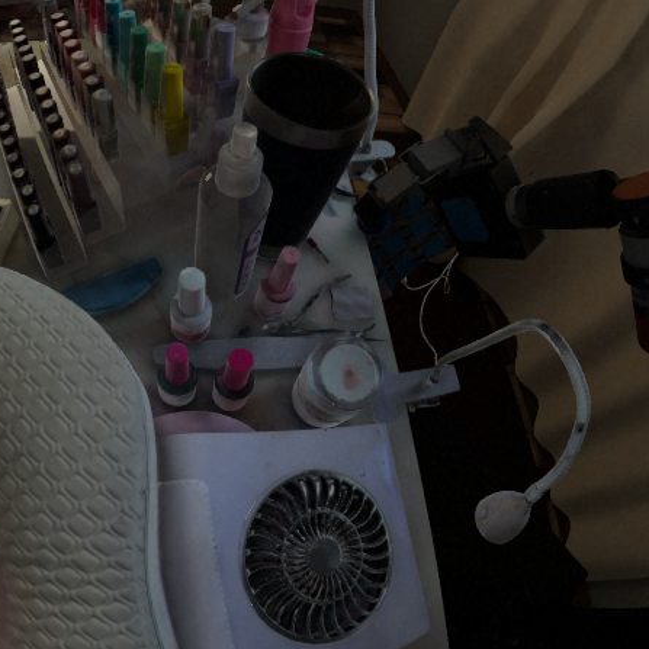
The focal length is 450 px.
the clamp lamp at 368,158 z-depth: 47 cm
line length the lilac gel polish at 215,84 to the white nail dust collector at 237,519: 29 cm
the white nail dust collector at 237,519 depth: 22 cm
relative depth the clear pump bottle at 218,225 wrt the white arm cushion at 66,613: 13 cm
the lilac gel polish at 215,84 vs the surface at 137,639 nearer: the surface at 137,639
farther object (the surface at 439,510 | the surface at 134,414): the surface at 439,510
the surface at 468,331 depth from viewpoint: 139 cm
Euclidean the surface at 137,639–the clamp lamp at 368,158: 47 cm
